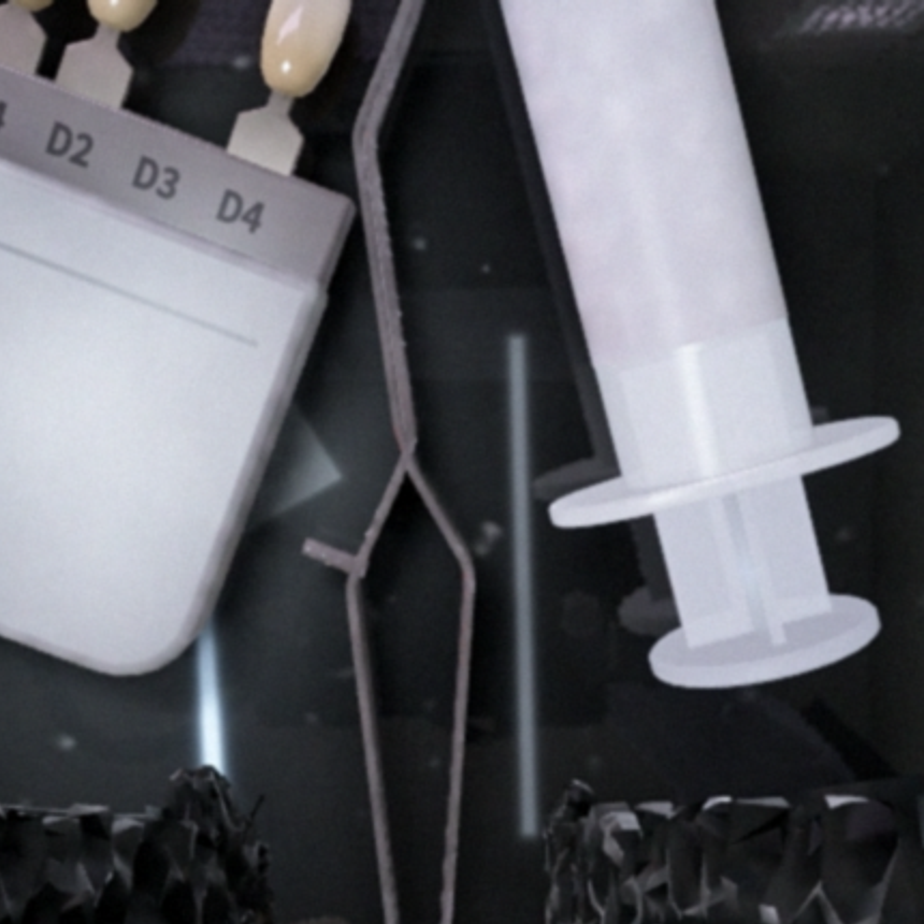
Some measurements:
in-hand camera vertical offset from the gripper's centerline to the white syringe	up: 6.3 centimeters
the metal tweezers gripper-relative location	left: 0.3 centimeters, up: 6.5 centimeters and forward: 3.4 centimeters
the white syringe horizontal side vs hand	right
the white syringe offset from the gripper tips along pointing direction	2.3 centimeters
